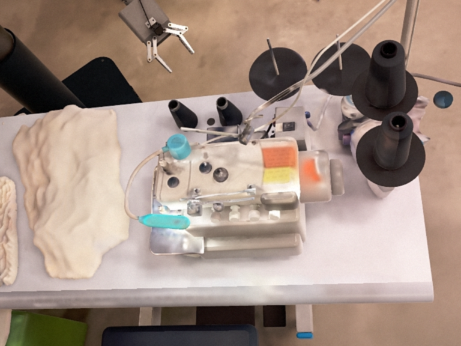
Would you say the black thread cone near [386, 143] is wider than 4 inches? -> no
